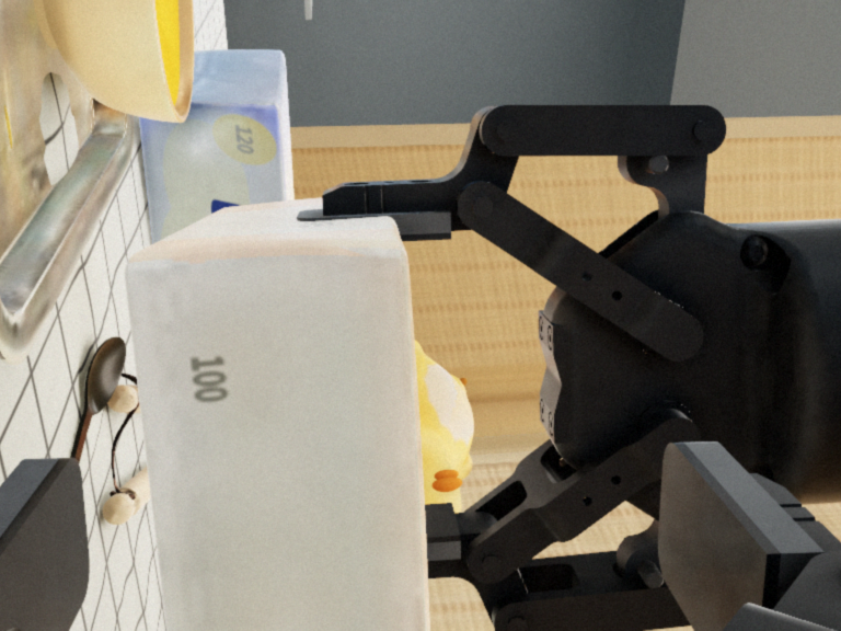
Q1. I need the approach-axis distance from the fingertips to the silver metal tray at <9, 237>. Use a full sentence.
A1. The forward offset of the silver metal tray at <9, 237> from the gripper's fingertips along the tool axis is 0.242 m.

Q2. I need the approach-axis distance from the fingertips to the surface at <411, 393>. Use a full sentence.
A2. The forward offset of the surface at <411, 393> from the gripper's fingertips along the tool axis is 0.042 m.

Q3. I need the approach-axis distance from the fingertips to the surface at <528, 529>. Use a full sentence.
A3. The forward offset of the surface at <528, 529> from the gripper's fingertips along the tool axis is 0.092 m.

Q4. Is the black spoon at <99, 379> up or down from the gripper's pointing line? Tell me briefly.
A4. Move the gripper down.

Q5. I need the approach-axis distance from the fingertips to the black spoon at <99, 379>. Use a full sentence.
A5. The forward offset of the black spoon at <99, 379> from the gripper's fingertips along the tool axis is 0.339 m.

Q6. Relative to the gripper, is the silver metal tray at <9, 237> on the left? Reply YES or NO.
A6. YES

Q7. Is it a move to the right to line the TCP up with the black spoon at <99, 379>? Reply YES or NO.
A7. NO

